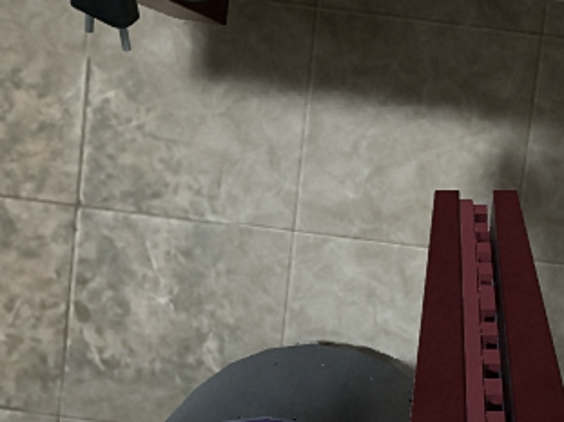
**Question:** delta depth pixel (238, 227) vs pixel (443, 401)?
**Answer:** Pixel (238, 227) is farther by 104.0 cm.

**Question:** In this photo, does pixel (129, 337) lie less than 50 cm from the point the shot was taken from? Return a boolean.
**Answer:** False

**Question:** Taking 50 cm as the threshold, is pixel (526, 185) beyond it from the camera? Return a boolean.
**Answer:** True

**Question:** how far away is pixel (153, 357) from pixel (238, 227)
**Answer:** Just about 28.2 cm.

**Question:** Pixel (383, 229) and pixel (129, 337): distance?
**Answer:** Close to 49.1 cm.

